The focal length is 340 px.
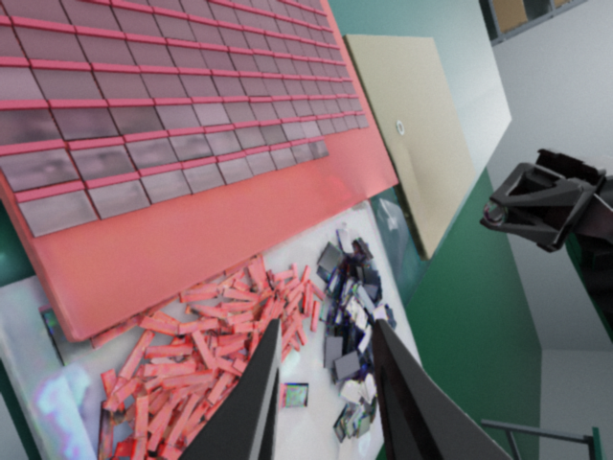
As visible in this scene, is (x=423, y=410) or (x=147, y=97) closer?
(x=423, y=410)

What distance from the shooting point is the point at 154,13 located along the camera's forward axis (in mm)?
250

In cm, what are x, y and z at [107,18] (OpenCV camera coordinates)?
(-13.0, -13.8, 22.2)

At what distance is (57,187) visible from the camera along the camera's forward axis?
174 millimetres

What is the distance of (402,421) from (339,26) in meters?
0.574

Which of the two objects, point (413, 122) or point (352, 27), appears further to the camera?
point (413, 122)

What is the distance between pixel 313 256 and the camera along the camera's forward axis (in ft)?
1.174

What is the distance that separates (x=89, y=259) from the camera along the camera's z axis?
0.181 metres

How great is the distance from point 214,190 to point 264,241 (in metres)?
0.057

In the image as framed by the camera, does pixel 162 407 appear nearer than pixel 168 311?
Yes

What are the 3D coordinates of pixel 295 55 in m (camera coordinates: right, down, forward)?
(-0.012, -0.195, 0.377)

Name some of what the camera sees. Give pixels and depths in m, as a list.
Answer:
- red strip (155, 354): 0.210 m

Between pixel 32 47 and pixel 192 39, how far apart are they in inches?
4.63

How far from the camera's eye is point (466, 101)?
114.4 centimetres

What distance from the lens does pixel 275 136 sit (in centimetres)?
31.5

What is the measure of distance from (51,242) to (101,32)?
0.453 feet

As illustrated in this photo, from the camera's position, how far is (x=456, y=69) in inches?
43.78

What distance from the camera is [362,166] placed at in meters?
0.429
